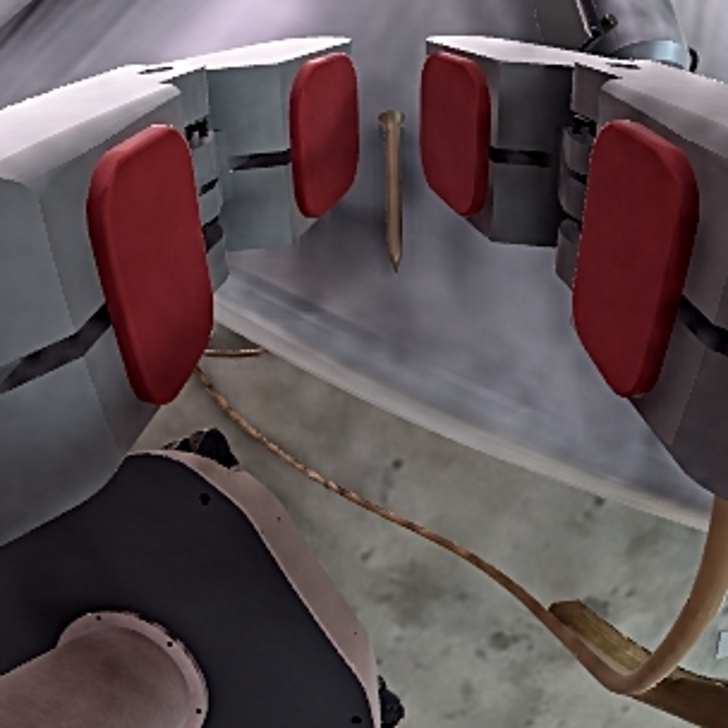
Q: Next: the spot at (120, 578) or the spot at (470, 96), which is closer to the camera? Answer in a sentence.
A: The spot at (470, 96) is closer to the camera.
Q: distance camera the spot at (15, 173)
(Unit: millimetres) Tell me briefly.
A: Looks like 40 millimeters.
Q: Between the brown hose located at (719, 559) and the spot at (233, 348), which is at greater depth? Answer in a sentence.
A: It would be the spot at (233, 348).
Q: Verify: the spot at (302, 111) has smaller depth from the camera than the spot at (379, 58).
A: yes
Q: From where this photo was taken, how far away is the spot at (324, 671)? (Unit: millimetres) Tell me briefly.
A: About 590 millimeters.
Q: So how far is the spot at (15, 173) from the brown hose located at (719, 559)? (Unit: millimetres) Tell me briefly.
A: Around 155 millimeters.
